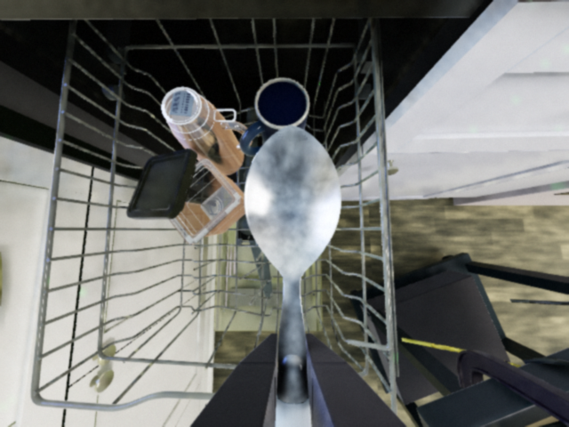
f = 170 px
(1) how far between the spoon at (307, 221) and the black rectangular slab at (172, 173)
Solution: 23.3 cm
(2) how far between the spot at (483, 73) and the glass at (184, 111)
Solution: 31.4 cm
(3) how far between the spot at (413, 420) and the spot at (293, 256)
Solution: 102.4 cm
(4) how far between the spot at (84, 170) and the spot at (84, 231)
Solution: 11.9 cm
(5) how far between the spot at (391, 40) and the spot at (99, 200)
Solution: 59.0 cm
(6) Depth estimate for the glass at (184, 111), please.
Solution: 20.2 cm
(7) Could you estimate how far the spoon at (307, 221) is from the camera?
Solution: 8.0 cm
